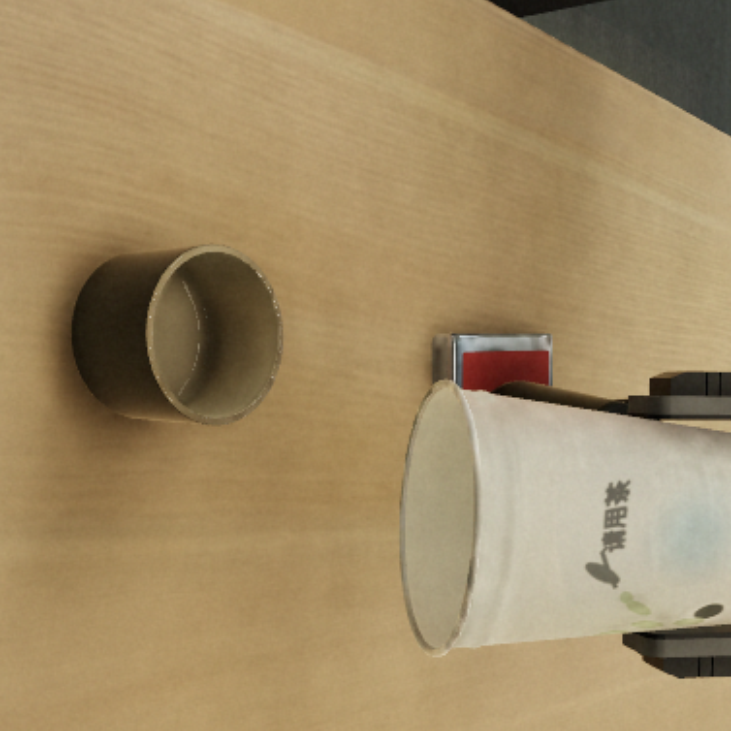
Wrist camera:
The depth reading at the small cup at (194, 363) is 41.1cm.
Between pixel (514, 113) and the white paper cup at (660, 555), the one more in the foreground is the white paper cup at (660, 555).
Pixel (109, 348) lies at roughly 36.6cm from the camera.
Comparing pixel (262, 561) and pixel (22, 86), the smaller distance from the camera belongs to pixel (22, 86).
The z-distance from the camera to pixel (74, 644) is 38.1cm.
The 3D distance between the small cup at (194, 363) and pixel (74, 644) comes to 10.1cm.
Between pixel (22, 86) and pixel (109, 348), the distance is 8.2cm.
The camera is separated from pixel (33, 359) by 37.0cm.
